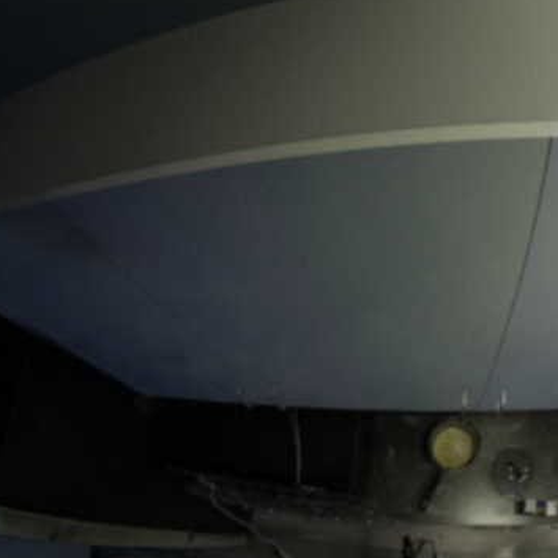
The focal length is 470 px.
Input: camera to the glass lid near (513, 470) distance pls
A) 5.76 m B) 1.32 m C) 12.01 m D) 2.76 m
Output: B
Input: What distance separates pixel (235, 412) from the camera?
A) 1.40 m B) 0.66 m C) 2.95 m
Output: A
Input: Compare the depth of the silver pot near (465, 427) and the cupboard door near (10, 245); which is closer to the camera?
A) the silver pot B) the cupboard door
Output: B
